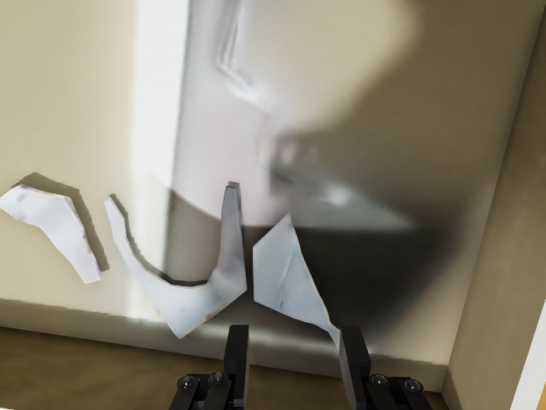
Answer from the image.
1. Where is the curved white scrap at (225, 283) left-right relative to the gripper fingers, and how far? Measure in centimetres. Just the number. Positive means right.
-3.7
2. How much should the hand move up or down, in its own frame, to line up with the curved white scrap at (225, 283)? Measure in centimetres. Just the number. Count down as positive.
3.5
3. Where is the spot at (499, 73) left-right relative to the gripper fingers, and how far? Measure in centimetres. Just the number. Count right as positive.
11.1
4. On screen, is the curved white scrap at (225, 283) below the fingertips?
no
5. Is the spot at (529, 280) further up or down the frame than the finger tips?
up
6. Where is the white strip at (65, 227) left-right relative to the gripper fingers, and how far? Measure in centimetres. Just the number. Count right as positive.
-13.1
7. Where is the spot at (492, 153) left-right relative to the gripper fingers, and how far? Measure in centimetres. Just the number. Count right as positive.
11.3
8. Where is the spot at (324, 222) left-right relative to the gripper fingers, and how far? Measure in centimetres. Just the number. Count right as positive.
2.2
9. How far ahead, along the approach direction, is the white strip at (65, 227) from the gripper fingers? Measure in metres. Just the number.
0.098
